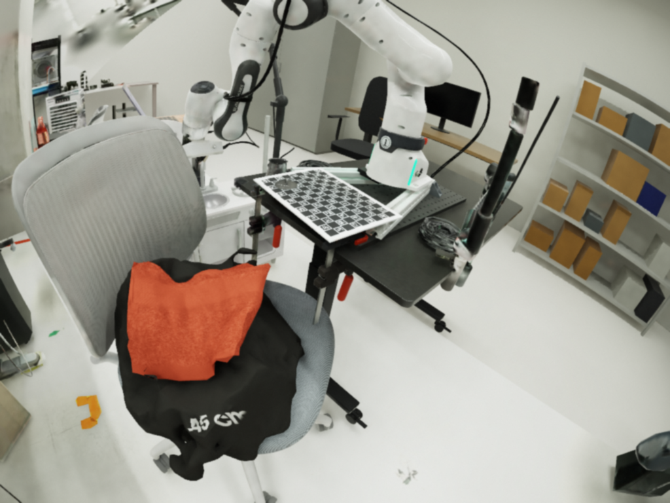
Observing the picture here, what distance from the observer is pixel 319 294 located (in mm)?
647

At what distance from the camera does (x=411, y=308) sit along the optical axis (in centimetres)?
165.9

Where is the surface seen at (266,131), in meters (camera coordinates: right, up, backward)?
(-0.362, 0.632, -1.505)

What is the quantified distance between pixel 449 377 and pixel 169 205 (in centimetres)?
133.6

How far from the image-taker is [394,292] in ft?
1.729

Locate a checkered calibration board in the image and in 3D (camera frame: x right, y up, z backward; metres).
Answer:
[330,198], at (-0.009, 0.117, -0.670)

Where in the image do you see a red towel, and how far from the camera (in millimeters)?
(207, 317), 473 millimeters

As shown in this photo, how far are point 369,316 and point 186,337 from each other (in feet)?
3.977

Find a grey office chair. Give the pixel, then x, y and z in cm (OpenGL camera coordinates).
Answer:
(127,201), at (-44.6, 10.8, -54.7)

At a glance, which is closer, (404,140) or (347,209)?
(347,209)

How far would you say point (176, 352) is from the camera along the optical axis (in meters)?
0.431

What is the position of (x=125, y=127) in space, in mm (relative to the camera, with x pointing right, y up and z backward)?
(-464, 274, -525)

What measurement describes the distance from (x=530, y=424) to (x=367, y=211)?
1.322 m

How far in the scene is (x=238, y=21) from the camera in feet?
1.907

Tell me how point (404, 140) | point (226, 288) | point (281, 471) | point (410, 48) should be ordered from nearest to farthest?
point (226, 288) → point (410, 48) → point (404, 140) → point (281, 471)

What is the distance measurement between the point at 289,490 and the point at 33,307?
1604mm

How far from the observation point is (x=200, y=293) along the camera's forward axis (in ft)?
1.630

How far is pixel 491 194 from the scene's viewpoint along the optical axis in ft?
1.037

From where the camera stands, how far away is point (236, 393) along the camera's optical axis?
1.343 ft

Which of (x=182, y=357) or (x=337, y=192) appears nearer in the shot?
(x=182, y=357)
